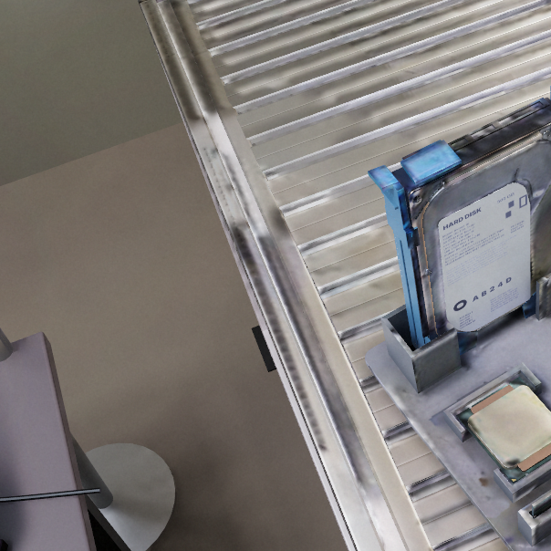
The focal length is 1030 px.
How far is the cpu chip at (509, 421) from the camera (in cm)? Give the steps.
True span: about 5.3 cm
Edge pixels: (488, 396), (545, 463)
Span in the image = sqrt((545 - 488)^2 + (463 - 396)^2) = 88 px
Distance from the camera = focal length * true span / span in the image = 1030 * 5.3 / 88 = 62.0 cm
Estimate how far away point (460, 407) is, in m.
0.60
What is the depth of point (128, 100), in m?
1.72
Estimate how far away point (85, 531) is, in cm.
93.0
